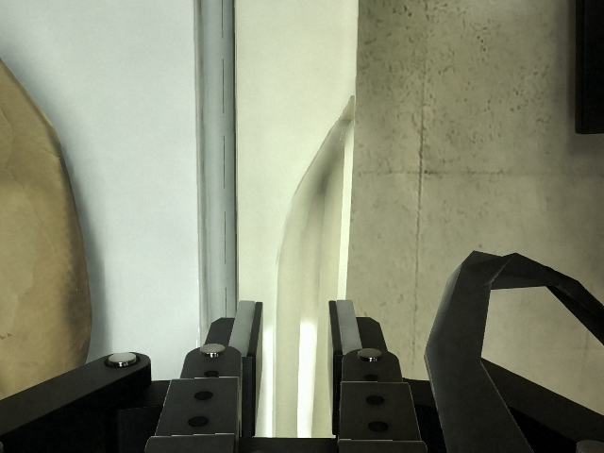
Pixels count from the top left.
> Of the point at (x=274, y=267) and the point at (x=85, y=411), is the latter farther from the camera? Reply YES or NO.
NO
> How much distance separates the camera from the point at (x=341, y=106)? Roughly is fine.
19cm, roughly.
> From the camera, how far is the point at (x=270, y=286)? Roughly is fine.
Close to 20cm.
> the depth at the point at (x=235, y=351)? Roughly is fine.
Looks like 14cm.
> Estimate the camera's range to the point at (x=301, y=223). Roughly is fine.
The depth is 23cm.
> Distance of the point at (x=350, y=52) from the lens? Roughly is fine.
About 19cm from the camera.
